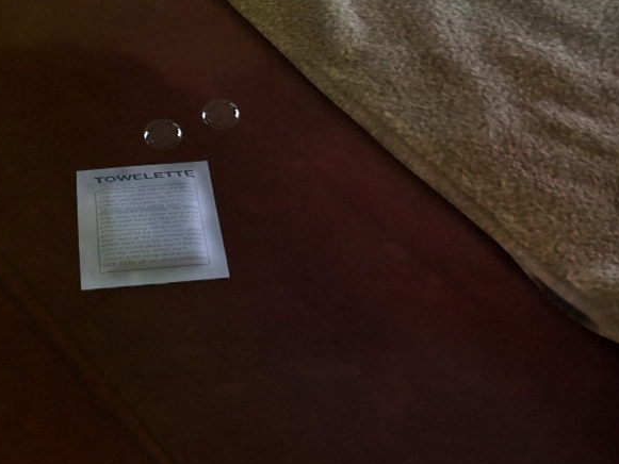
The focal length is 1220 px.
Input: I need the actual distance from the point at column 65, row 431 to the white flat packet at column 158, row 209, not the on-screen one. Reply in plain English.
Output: Measured point to point, the point at column 65, row 431 and the white flat packet at column 158, row 209 are 12.8 cm apart.
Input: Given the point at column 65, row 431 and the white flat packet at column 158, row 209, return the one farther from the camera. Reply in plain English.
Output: Of the point at column 65, row 431 and the white flat packet at column 158, row 209, the one farther from the camera is the white flat packet at column 158, row 209.
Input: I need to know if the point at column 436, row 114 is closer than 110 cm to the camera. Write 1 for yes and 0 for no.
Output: 1
